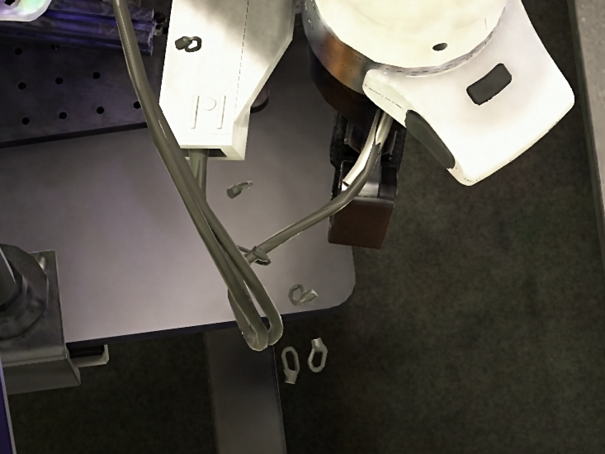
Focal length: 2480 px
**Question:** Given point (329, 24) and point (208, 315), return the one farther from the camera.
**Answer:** Point (208, 315).

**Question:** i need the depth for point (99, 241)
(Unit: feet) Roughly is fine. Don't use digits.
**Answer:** Five feet.

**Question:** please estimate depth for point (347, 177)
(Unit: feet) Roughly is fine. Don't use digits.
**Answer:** Four feet.

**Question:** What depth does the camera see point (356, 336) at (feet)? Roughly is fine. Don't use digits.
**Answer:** Eight feet.

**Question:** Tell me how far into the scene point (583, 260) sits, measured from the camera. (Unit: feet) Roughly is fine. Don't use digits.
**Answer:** Eight feet.

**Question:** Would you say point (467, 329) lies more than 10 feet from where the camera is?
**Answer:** No.

